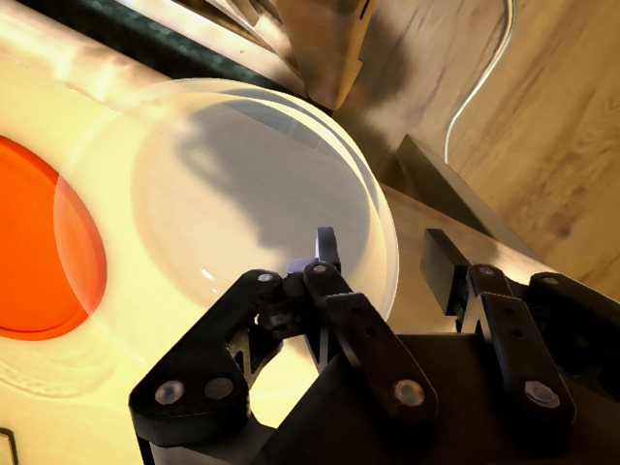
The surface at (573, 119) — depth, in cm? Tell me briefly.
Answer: Roughly 88.0 cm from the viewpoint.
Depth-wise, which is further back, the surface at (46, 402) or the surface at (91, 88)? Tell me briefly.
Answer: Probably the surface at (46, 402).
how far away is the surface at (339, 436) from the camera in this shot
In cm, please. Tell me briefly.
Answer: It's roughly 7.0 cm from the lens.
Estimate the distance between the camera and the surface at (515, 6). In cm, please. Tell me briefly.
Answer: Close to 80.2 cm.
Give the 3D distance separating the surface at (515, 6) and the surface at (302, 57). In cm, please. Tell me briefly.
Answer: Straight line: 85.2 cm.
